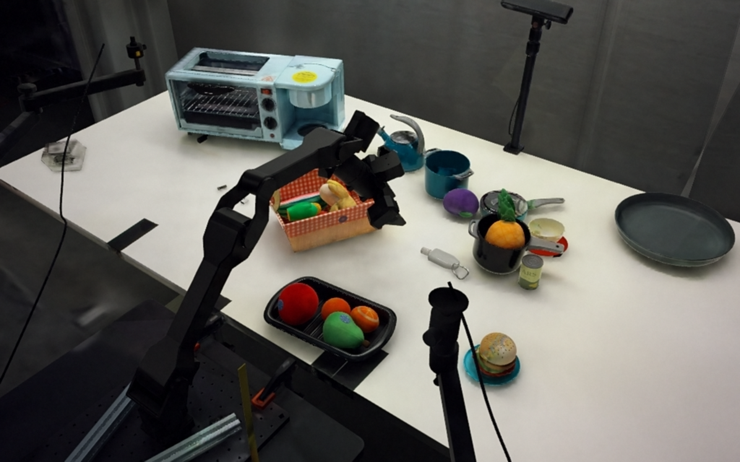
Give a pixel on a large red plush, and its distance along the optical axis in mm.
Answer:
(295,307), 1176 mm

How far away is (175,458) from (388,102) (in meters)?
1.772

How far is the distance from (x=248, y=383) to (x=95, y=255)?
1694 mm

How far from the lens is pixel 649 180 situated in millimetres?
2090

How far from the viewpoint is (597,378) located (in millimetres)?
1122

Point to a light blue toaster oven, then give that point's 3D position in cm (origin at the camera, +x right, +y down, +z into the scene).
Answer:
(293, 95), at (-20.2, -35.5, 164.1)

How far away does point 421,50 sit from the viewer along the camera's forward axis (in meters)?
2.285

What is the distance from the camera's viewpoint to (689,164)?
199.1 cm

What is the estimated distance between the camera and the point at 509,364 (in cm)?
110.1

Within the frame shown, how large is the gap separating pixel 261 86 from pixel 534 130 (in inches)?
40.86

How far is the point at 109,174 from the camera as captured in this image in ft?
5.475

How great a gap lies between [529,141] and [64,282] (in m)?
1.861

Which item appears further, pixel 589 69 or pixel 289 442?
pixel 589 69

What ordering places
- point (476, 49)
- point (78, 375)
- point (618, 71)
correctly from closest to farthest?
point (78, 375), point (618, 71), point (476, 49)

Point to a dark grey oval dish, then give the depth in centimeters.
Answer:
(697,236), 142.4 centimeters

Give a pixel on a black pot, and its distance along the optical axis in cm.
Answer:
(482, 253), 131.4 cm

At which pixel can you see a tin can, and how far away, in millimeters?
(535, 267), 1265 millimeters

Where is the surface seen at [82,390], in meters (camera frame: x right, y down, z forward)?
(-0.535, 0.298, 1.166)

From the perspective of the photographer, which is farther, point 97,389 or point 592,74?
point 592,74

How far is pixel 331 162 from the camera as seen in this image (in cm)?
113.1

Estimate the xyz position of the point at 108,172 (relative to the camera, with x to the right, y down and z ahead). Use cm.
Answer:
(-70.2, -15.8, 167.7)

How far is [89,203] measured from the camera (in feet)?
5.129
